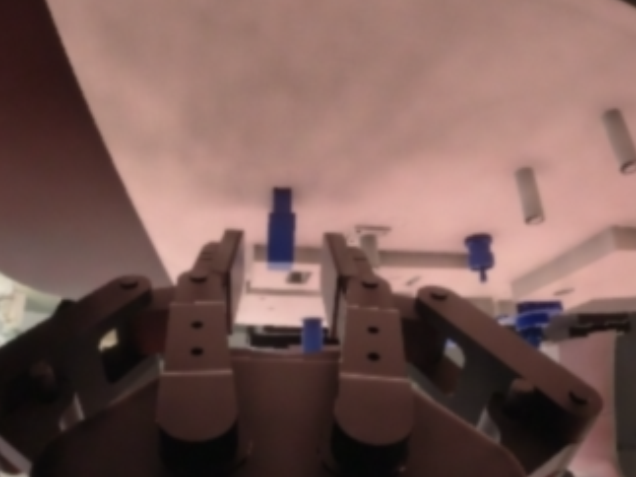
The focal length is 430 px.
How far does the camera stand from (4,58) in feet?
0.279

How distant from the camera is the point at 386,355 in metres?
0.078

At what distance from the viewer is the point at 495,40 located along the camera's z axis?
3.38 inches

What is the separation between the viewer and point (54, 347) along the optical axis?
75mm

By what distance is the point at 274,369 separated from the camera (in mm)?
81

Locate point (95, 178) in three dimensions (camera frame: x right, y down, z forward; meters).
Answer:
(-0.088, -0.024, 0.152)

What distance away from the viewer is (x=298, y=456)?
2.41 inches

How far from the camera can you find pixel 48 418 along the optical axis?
0.066 metres

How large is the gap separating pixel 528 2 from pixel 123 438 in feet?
0.373

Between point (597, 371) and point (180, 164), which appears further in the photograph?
point (597, 371)

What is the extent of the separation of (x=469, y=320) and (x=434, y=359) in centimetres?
1.9

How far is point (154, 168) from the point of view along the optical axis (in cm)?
13.5

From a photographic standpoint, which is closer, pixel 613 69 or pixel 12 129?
pixel 613 69

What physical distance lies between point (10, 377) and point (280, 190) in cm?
10.7

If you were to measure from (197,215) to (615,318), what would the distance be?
742 millimetres

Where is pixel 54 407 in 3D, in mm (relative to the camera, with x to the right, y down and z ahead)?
(-51, 34, 69)

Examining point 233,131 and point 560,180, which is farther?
point 560,180
